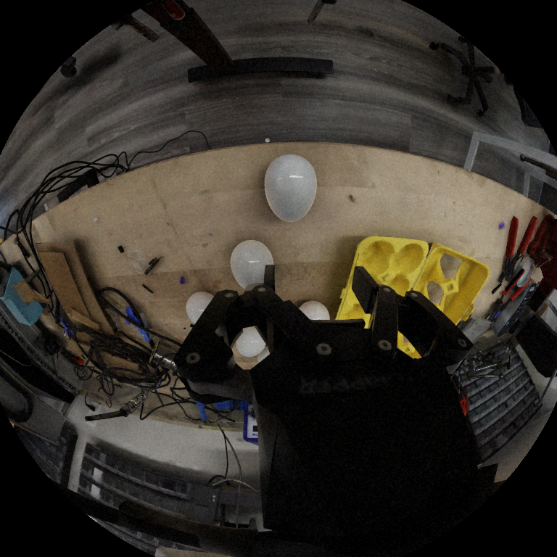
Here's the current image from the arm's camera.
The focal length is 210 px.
- Estimate the distance from the camera to the white egg seen at (296,201). Use centimetres. Answer in a sentence.
- The white egg seen at (296,201) is at a depth of 15.9 cm.
- Which is nearer to us in this shot, the surface at (344,154) or the red handled pliers seen at (510,240)? Answer in a sentence.
- When the surface at (344,154) and the red handled pliers seen at (510,240) are compared by distance to the camera, the closer is the surface at (344,154).
- What's the distance from my viewpoint to the surface at (423,358) in centimetres? Answer in a sentence.
- The surface at (423,358) is at a depth of 7.8 cm.
- Depth of the surface at (299,366) from the viewer in centimetres? Answer in a sentence.
- The estimated depth of the surface at (299,366) from the camera is 7.4 cm.
- Where along the depth axis is the surface at (301,87), counting from the camera in centimetres? Answer in a sentence.
- The z-distance from the camera to the surface at (301,87) is 71.8 cm.
- Calculate the distance from the red handled pliers seen at (510,240) to the white egg seen at (296,201). Use centimetres. Answer in a sentence.
- The direct distance between the red handled pliers seen at (510,240) and the white egg seen at (296,201) works out to 42.3 cm.
- If you measured straight from the surface at (293,201) to the surface at (303,203) with a ruler, what would you get in centimetres? Answer in a sentence.
- Between the surface at (293,201) and the surface at (303,203), the distance is 0.9 cm.
